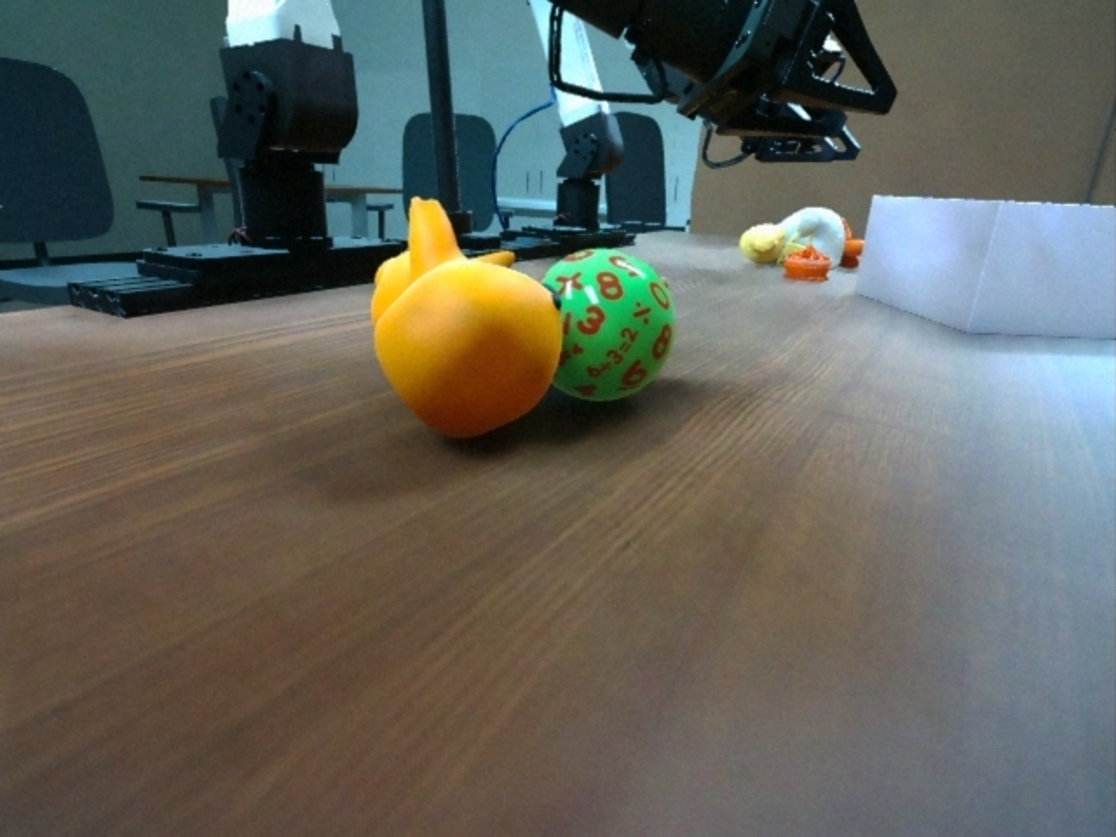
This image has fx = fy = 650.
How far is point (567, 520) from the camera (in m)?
0.19
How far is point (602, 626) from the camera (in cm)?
14.5
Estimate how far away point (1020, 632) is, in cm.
15.1
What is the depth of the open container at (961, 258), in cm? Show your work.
True size ≈ 9.5 cm
Opposite edges: (984, 334), (990, 200)
Apparent size = √((990 − 984)² + (334 − 200)²) = 134 px
Distance from the camera = focal length × true size ÷ apparent size = 650 × 9.5 ÷ 134 = 46.1 cm
